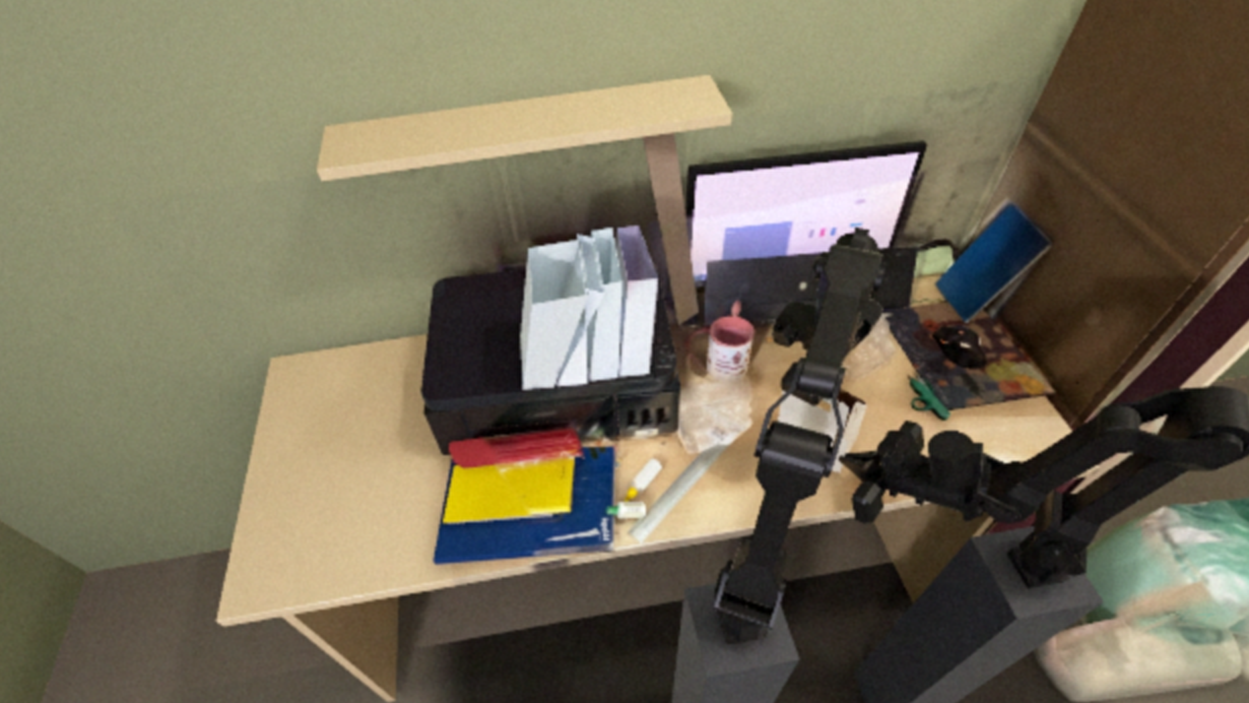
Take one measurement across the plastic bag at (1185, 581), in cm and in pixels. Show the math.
Actual size ≈ 45.7 cm
Endpoints: (1174, 504), (1200, 686)
Apparent size = √((1200 - 1174)² + (686 - 504)²) = 184 px
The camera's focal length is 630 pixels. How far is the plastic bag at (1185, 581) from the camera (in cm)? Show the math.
Distance = focal length · actual size / apparent size = 630 · 45.7 / 184 = 156.5 cm
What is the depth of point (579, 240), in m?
0.98
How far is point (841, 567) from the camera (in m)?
1.81
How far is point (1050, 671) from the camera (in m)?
1.59
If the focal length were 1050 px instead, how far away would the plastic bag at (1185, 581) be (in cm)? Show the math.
Distance = focal length · actual size / apparent size = 1050 · 45.7 / 184 = 260.8 cm
